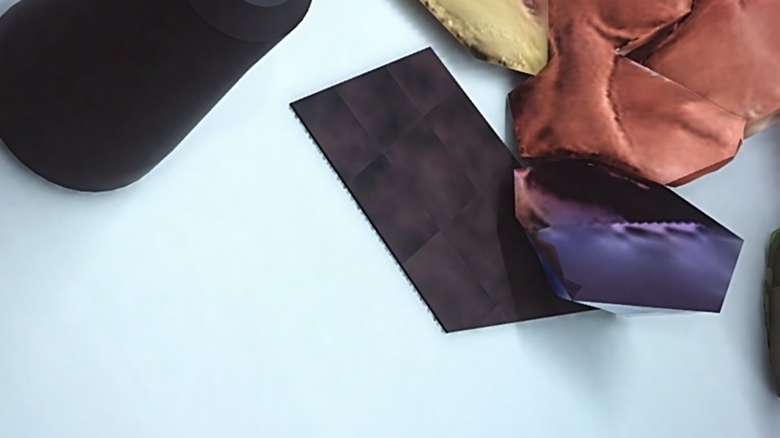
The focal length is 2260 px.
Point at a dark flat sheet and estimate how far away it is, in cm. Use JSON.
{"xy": [473, 245], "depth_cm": 104.1}
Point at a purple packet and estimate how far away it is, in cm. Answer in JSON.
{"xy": [637, 235], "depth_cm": 103.3}
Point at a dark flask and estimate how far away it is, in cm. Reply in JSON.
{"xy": [169, 16], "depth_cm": 82.6}
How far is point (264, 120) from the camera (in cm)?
100.2
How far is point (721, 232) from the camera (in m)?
1.035
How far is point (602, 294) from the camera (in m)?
1.024
